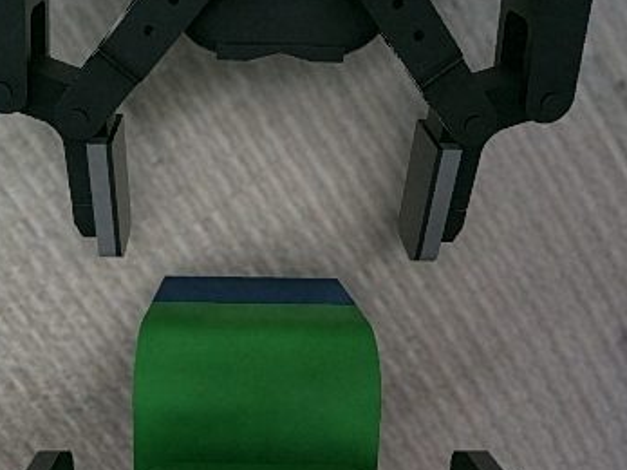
Between the surface at (x=566, y=248) and the surface at (x=456, y=71), the lens is nearest to the surface at (x=456, y=71).
The image puts the blue block at (x=318, y=293) at a depth of 20.9 centimetres.
Between the blue block at (x=318, y=293) and the surface at (x=102, y=87), the distance is 9.5 centimetres.
The depth at the surface at (x=617, y=98) is 23.7 centimetres.
